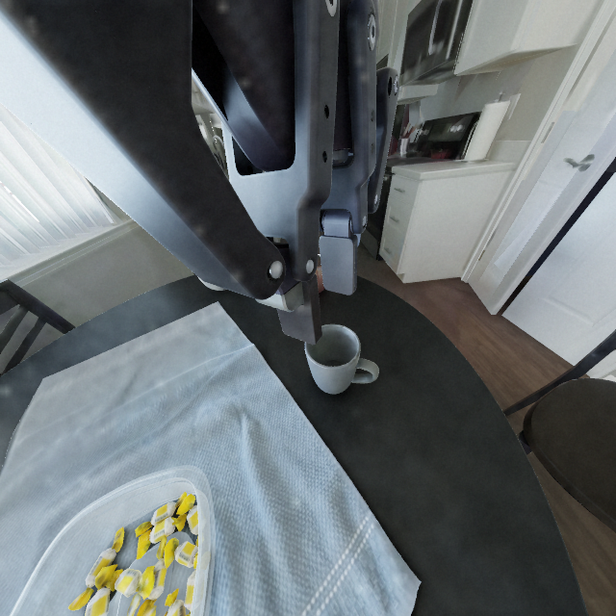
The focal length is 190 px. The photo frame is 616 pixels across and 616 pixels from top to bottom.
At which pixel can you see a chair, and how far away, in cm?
[7,302], 52.9 cm

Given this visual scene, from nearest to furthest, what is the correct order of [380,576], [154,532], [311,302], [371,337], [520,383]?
[311,302] → [380,576] → [154,532] → [371,337] → [520,383]

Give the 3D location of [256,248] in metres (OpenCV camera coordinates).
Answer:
(-0.012, -0.014, 0.044)

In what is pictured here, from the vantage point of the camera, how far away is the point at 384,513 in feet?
0.772

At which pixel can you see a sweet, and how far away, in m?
(105, 558), 0.216 m

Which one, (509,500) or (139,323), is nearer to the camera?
(509,500)

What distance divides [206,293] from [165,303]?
5.10 inches

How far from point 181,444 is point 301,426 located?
19.4 cm

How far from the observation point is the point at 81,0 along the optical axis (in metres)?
0.019

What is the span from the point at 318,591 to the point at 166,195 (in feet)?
1.159

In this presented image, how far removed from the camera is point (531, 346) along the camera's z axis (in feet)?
4.016

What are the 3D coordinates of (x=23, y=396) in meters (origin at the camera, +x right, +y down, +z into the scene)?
(-0.607, 0.188, 0.405)

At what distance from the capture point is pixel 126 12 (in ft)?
0.069

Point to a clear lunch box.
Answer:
(44, 588)

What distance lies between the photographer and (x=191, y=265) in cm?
5.2

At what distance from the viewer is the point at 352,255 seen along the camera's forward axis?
0.106 m

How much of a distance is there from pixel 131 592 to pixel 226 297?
1.769ft

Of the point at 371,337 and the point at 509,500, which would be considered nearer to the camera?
the point at 509,500

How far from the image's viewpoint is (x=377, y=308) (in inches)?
20.39

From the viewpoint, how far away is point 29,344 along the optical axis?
22.16 inches

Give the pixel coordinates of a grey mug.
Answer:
(336, 353)
